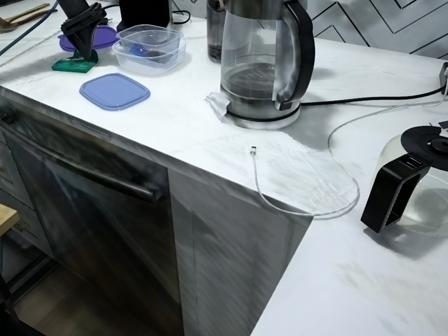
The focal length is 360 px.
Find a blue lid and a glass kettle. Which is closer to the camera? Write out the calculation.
Blue lid: at (110, 90), depth ≈ 79.0 cm
Glass kettle: at (260, 91), depth ≈ 60.7 cm
Compare the depths: 60.7 < 79.0
Answer: glass kettle
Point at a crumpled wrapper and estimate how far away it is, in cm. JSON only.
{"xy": [217, 98], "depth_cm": 68.7}
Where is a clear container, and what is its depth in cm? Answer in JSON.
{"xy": [134, 61], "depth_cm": 83.2}
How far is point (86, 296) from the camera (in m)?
1.39
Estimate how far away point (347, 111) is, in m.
0.69
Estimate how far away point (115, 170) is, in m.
0.77
